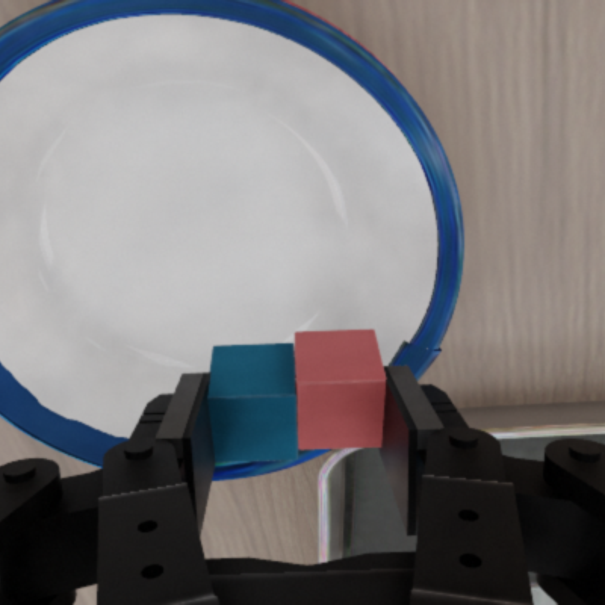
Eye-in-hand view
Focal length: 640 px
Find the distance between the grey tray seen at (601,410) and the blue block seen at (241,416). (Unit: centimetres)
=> 15.7 centimeters
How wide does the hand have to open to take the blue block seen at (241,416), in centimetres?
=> 2.0 centimeters
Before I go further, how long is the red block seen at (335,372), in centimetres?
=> 2.8 centimeters
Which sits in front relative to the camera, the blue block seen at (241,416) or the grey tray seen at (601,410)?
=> the blue block
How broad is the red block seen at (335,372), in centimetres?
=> 2.0 centimeters
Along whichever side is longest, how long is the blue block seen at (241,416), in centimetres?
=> 2.8 centimeters
